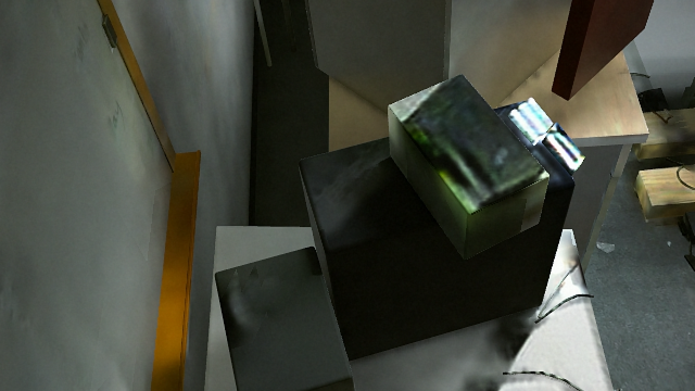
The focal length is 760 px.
Straight-line distance, the spot at 428,2 to the dark grey box located at 299,322? Report lengths in feet. No need to be exact. -> 2 feet
need distance the red rectangular block located at 610,33 to the spot at 384,224
Report lengths in feet. No need to be exact. -> 2 feet
Compute the depth of the red rectangular block located at 610,33 in camera coordinates. Report lengths in feet. No need to be exact. -> 5 feet
